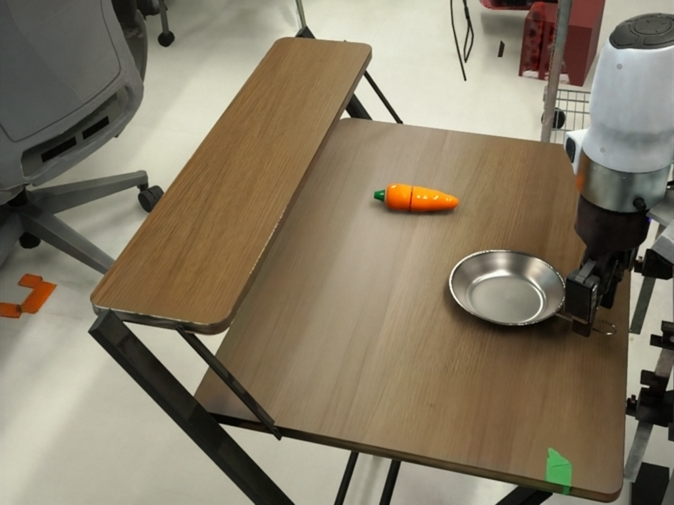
The camera is separated from the silver steel pan at column 497, row 290 by 111.9 cm.
The camera is separated from the orange toy carrot at column 400, row 198 by 122.9 cm.
The camera is separated from point column 326, row 139 by 116.7 cm.
The camera is separated from point column 45, row 396 by 192.9 cm.
The camera is separated from point column 591, row 447 by 92.9 cm.
